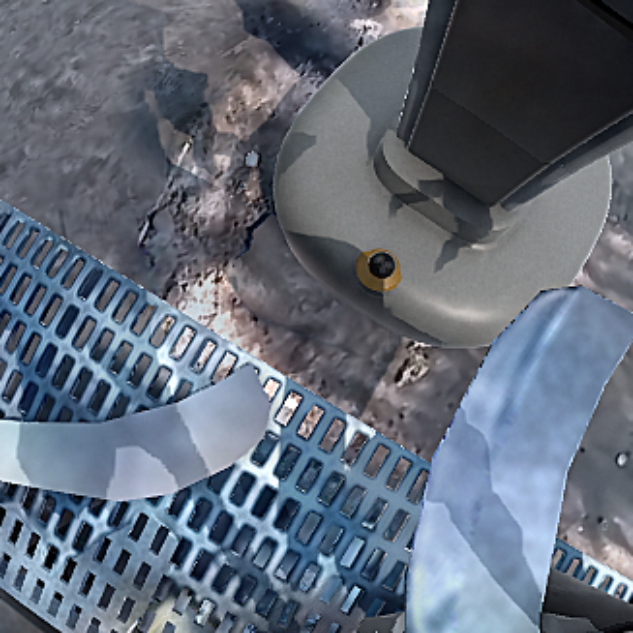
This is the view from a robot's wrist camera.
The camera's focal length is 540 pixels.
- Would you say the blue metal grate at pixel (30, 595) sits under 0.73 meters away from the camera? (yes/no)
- Yes.
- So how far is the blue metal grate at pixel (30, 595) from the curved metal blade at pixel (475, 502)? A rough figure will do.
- Around 0.40 meters.
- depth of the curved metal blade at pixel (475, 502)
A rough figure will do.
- Roughly 0.20 meters from the viewpoint.
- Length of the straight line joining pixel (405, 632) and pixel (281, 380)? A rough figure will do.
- ~0.24 meters
